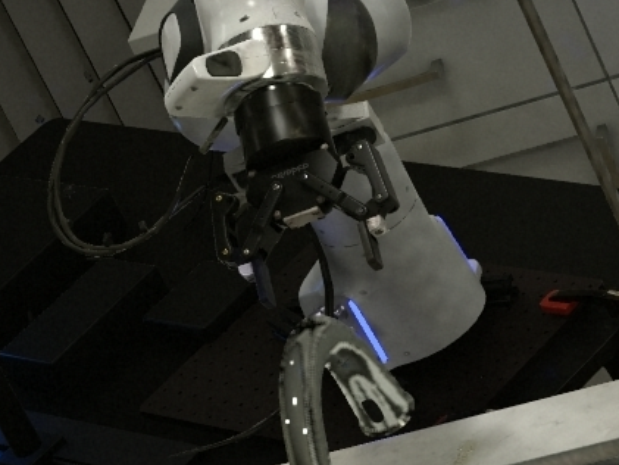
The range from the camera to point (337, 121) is 296 cm.
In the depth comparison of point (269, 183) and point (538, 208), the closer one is point (269, 183).
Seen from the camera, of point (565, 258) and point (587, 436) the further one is point (565, 258).
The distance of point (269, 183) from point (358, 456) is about 52 cm.
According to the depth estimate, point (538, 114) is 436 cm from the camera.
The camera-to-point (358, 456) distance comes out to 334 cm.
